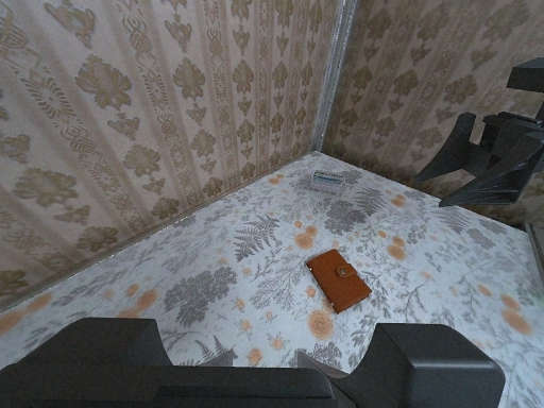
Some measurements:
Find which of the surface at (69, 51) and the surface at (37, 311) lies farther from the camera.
The surface at (37, 311) is more distant.
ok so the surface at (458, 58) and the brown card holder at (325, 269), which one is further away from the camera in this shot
The surface at (458, 58) sits farther back.
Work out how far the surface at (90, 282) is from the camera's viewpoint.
It's roughly 32.6 cm from the lens.
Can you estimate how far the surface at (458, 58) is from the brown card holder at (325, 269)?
It's about 66.7 cm.
